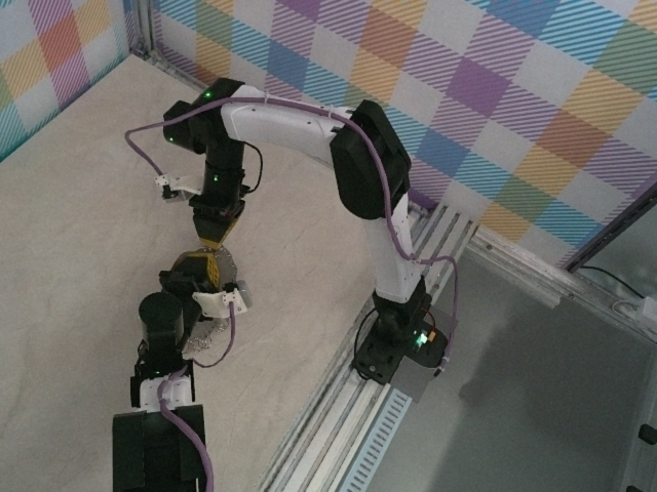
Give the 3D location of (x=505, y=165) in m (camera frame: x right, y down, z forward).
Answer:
(0.322, -0.146, 1.091)

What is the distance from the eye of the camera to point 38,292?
0.991 metres

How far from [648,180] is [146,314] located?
31.40 inches

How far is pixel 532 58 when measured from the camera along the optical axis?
0.911 m

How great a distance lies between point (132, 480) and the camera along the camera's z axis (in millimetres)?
573

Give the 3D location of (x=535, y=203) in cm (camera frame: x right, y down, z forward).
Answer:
(38.7, -8.0, 112.2)

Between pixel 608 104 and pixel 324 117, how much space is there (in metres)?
0.453

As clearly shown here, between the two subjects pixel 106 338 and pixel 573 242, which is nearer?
pixel 106 338

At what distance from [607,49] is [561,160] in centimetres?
22.1

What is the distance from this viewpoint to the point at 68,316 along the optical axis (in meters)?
0.982

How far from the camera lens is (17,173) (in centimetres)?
109.1

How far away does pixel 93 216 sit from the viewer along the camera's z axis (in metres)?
1.078

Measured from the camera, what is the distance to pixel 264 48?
1.187 metres

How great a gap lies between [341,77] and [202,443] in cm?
76.2

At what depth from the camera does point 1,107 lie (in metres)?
1.058

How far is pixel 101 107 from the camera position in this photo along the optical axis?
1.199m

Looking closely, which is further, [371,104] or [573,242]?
[573,242]

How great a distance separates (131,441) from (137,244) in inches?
21.18

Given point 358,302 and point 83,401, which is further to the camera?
point 358,302

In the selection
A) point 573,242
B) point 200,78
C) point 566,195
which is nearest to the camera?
point 566,195

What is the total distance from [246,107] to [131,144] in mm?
180

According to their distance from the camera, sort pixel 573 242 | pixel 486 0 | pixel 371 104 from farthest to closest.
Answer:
pixel 573 242 → pixel 486 0 → pixel 371 104

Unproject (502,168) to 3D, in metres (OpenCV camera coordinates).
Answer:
(0.319, -0.142, 1.100)
